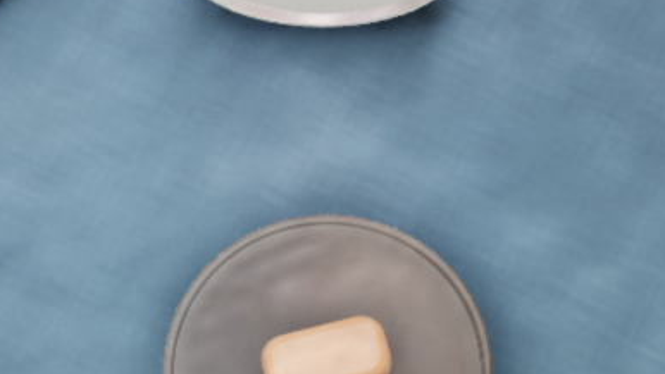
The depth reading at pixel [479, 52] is 13.7 in.
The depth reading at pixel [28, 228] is 13.3 in.
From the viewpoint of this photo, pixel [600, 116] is 13.5 in away.
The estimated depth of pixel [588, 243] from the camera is 13.1 in.
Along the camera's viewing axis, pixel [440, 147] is 13.4 in out.
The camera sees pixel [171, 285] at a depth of 13.1 in.
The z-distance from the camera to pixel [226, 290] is 12.5 in.
